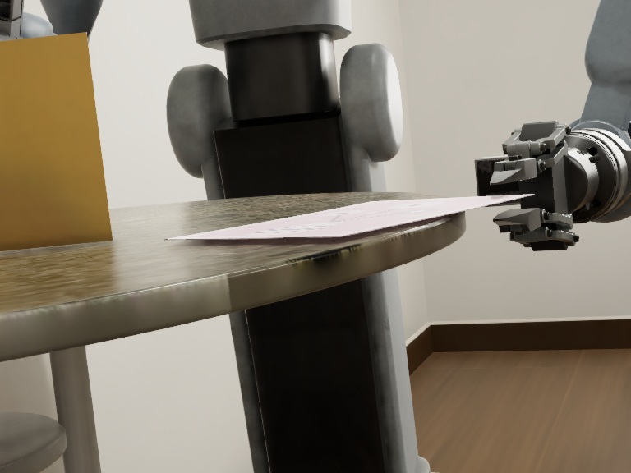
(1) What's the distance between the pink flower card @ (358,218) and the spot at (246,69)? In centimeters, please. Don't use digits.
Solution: sixty-two centimetres
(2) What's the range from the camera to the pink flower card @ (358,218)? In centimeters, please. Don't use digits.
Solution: fifty-six centimetres
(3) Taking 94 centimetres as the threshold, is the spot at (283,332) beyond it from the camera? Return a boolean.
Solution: true
